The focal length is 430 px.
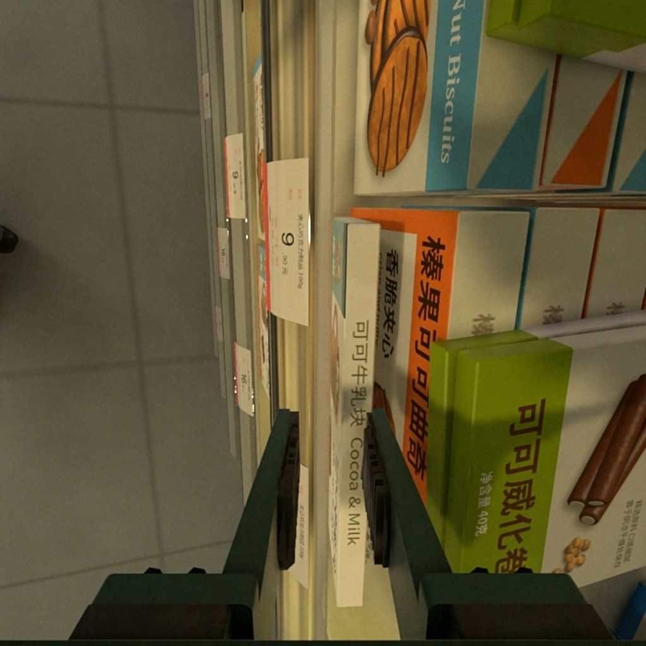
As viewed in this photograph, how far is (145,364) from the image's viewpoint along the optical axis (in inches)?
58.13

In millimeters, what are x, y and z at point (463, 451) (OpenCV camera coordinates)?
(44, 40, 134)

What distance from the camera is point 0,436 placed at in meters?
1.404

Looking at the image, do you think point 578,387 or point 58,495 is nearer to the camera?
point 578,387

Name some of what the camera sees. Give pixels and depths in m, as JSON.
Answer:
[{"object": "shelf price rail", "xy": [284, 55], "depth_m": 0.206}, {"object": "biscuit box", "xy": [484, 122], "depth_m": 0.126}]

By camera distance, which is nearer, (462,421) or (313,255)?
(462,421)

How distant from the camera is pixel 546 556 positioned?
15.4cm

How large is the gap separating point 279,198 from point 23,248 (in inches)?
54.40

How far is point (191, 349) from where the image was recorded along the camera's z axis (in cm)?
150.8

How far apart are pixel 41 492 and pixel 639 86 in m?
1.850

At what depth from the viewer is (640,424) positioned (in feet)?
0.491

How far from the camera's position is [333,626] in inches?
10.03

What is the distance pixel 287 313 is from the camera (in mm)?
238

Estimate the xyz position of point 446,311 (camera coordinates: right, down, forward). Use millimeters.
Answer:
(40, -4, 140)

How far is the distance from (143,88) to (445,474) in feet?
4.798

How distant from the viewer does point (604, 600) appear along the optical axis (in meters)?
0.378

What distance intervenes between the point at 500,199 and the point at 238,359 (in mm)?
367

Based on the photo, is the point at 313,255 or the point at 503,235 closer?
the point at 503,235
